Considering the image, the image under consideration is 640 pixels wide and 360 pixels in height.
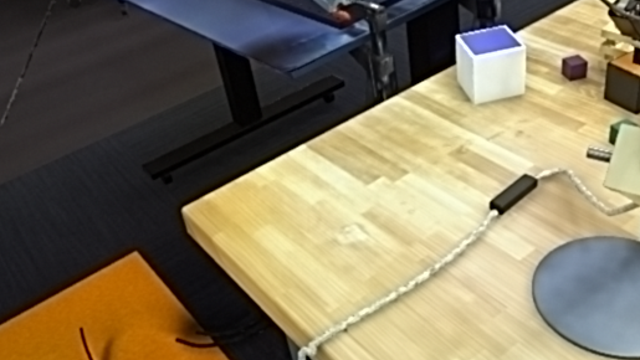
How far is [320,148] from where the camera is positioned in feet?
2.940

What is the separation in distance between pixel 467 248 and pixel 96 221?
61.90 inches

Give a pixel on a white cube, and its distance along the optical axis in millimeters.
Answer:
(489, 78), 903 millimeters

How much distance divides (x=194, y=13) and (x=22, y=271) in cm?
104.3

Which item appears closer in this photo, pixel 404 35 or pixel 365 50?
pixel 365 50

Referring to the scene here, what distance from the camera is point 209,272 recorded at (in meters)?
1.809

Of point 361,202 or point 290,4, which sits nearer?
point 361,202

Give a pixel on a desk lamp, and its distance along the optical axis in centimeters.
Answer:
(588, 291), 62.6 centimeters

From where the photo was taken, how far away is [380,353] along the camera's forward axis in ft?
2.037

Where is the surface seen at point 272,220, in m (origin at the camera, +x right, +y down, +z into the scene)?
(-0.054, 0.046, 0.793)

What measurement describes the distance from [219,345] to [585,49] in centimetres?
103.0

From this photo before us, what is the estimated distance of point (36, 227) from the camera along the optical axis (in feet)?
6.815

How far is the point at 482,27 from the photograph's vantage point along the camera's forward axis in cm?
125.3

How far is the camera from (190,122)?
96.14 inches

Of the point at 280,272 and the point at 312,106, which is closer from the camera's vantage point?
the point at 280,272

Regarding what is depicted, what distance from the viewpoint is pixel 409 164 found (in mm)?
840

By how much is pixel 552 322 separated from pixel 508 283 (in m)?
0.063

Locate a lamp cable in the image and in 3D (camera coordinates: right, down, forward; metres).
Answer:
(530, 183), at (0.230, 0.003, 0.755)

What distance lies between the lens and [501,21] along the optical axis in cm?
271.9

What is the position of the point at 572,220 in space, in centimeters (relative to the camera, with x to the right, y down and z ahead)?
(26.3, 4.2, 72.0)
